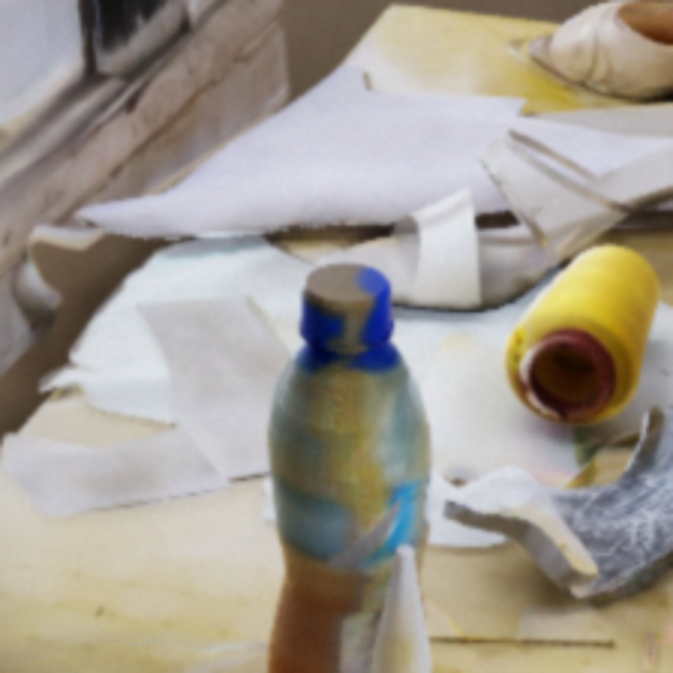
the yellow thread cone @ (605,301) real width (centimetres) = 6.9
